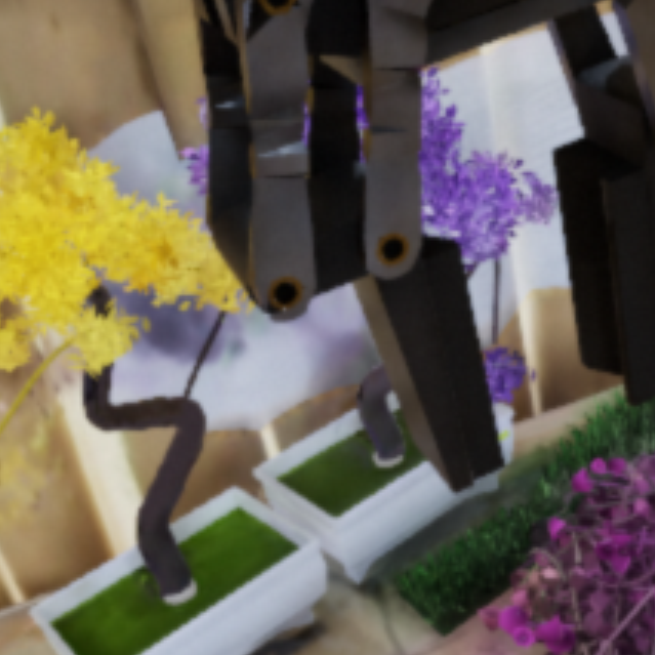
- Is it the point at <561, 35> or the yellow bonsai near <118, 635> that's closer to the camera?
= point at <561, 35>
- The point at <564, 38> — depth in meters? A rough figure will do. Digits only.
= 0.20
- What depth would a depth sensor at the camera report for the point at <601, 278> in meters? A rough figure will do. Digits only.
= 0.22
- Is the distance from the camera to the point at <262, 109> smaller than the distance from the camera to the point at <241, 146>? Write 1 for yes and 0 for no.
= 1
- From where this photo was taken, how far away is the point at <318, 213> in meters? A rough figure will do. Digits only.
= 0.18
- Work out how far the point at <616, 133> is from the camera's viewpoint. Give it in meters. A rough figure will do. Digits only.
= 0.20
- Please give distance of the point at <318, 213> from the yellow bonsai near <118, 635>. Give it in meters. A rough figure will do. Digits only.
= 0.27
